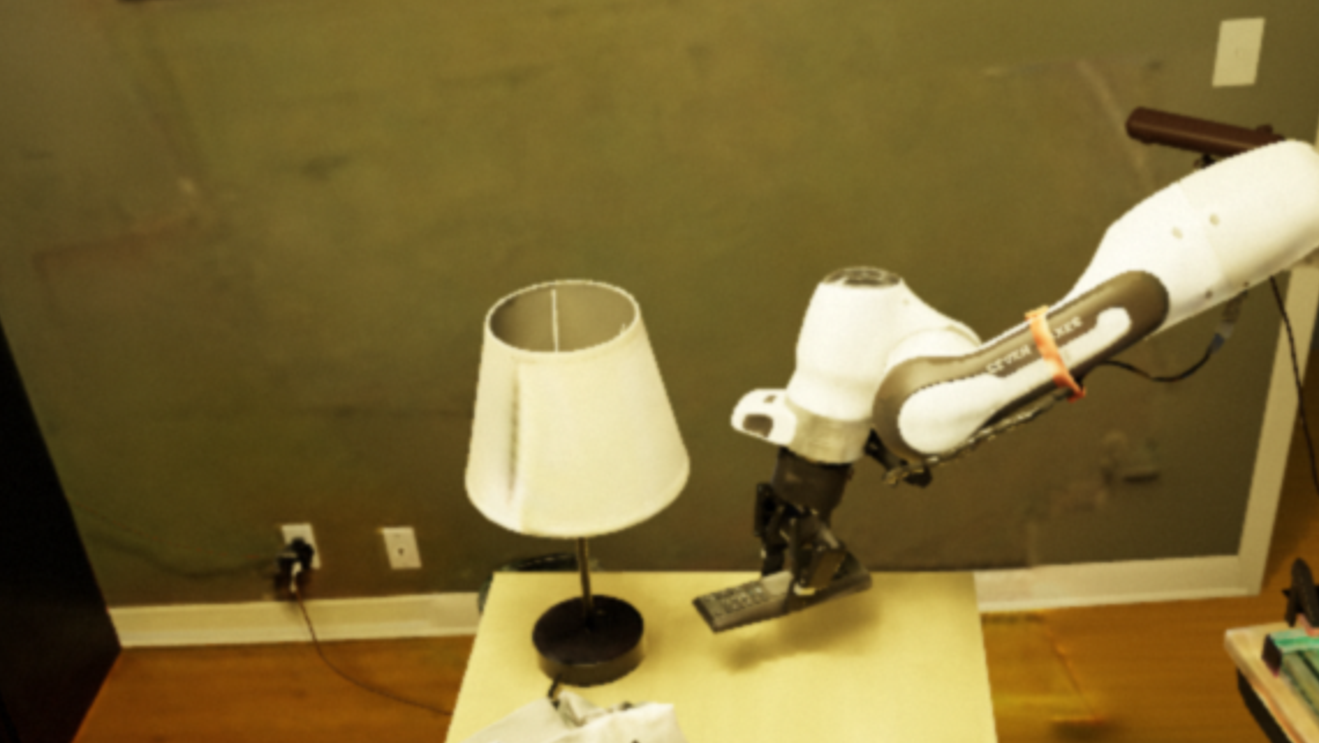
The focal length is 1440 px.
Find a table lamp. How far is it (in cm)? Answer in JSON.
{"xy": [565, 378], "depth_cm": 128.7}
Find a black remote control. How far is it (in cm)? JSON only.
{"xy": [746, 607], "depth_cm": 146.5}
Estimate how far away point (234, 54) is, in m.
2.62
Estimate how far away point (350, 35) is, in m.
2.58
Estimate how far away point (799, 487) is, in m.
1.40
